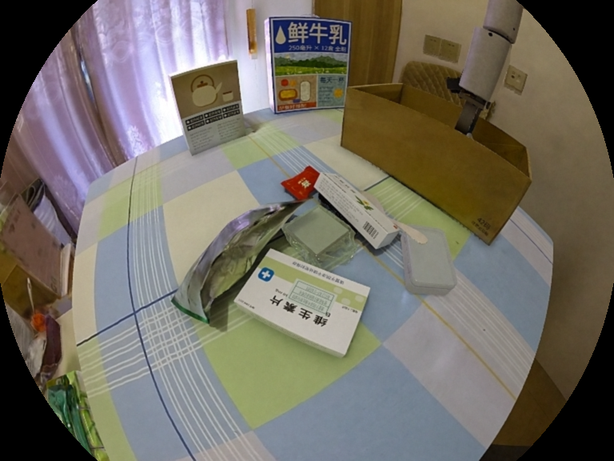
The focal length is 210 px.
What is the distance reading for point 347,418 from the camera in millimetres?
134

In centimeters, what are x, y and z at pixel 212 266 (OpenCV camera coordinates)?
(-8.1, 3.1, 17.1)

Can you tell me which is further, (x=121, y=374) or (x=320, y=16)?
(x=320, y=16)

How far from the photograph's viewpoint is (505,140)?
0.911 feet

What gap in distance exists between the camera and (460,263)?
0.236 m

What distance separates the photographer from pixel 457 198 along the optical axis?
266 mm

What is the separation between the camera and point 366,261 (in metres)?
0.247

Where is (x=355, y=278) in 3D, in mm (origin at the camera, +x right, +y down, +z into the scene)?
(54, 54, 232)

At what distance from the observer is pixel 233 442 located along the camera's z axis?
0.374 ft

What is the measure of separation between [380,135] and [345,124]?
82 millimetres

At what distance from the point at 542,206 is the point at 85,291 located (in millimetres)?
1352

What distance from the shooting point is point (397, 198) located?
322 millimetres

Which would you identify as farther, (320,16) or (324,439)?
(320,16)

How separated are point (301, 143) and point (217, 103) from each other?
198 millimetres

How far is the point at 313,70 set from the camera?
47.3 centimetres

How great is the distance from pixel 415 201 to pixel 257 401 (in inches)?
13.54

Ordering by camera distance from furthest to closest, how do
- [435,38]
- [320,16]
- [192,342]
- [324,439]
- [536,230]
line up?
[435,38] → [320,16] → [536,230] → [192,342] → [324,439]
